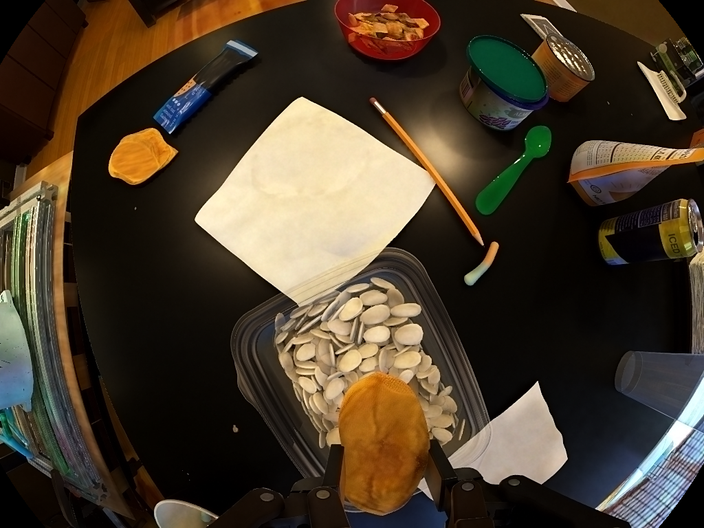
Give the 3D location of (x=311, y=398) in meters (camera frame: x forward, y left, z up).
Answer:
(0.192, 0.030, -0.101)

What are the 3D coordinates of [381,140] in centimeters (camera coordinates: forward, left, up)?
(25.2, -2.9, 12.0)

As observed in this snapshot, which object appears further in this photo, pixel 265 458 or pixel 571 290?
pixel 571 290

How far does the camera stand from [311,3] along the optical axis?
268 millimetres

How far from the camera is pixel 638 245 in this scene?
0.18m

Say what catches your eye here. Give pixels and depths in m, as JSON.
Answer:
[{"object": "white napkin", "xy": [302, 216], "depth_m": 0.241}, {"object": "green lid", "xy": [523, 80], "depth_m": 0.194}, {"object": "snack packet", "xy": [210, 82], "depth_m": 0.238}]

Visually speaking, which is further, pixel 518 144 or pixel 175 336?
pixel 518 144

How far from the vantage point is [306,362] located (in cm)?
19.8

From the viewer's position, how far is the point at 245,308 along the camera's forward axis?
23.6 centimetres

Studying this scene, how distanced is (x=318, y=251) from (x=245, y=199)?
3.31 inches

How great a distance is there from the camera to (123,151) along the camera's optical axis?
0.24 m

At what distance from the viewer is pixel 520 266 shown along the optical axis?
24.7cm

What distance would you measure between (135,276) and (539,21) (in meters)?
0.71

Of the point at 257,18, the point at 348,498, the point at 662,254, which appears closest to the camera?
the point at 348,498

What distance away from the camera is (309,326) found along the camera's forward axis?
0.630 feet

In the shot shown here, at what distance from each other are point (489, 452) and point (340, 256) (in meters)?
0.27

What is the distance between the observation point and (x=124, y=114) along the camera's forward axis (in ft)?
0.81

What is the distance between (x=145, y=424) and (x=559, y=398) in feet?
1.59
